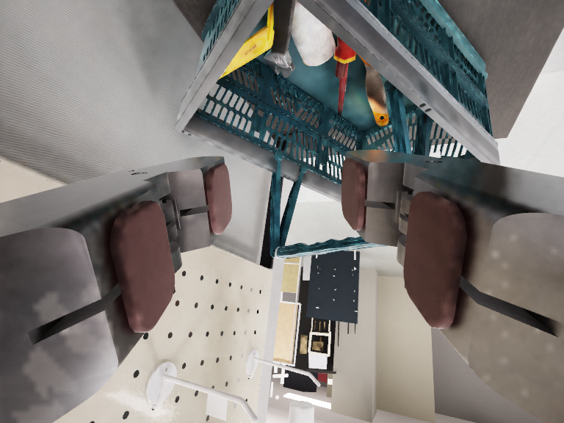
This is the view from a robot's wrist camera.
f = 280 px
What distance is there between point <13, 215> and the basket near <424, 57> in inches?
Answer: around 12.0 in
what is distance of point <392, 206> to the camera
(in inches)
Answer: around 4.3 in
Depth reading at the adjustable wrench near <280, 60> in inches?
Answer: around 13.7 in
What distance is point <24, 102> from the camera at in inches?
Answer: around 7.9 in
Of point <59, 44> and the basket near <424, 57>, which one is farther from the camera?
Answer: the basket near <424, 57>
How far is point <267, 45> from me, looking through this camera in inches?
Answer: around 12.4 in
